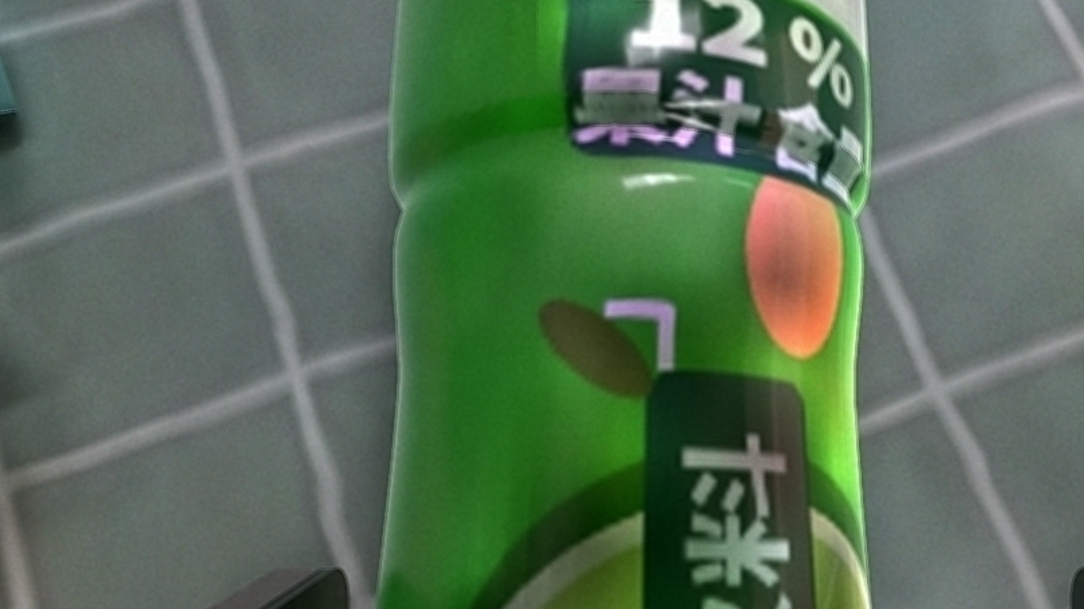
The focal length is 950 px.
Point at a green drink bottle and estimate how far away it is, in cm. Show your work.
Pixel: (576, 99)
Endpoints: (396, 329), (857, 329)
Span in the image = 857 - 396 = 461 px
Physical span ~ 5.3 cm
Distance = focal length * physical span / span in the image = 950 * 5.3 / 461 = 10.9 cm
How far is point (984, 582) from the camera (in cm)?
14.7
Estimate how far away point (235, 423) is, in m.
0.150
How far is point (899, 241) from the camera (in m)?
0.161
